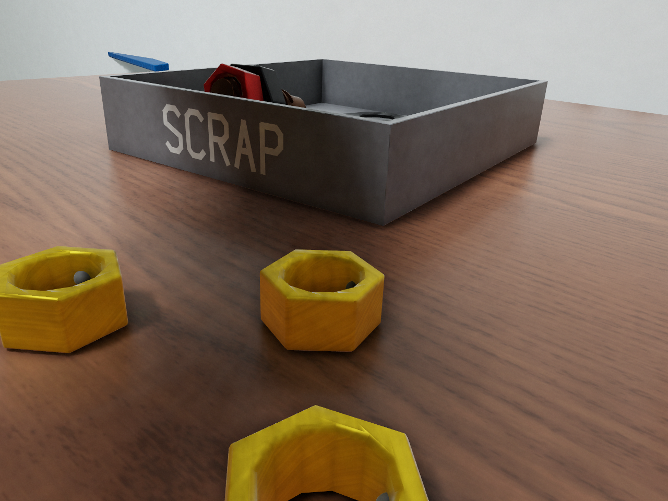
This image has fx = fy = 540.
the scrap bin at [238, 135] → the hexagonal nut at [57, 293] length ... 141 mm
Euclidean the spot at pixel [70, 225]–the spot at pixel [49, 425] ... 119 mm
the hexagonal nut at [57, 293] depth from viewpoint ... 131 mm
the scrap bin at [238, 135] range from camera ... 255 mm
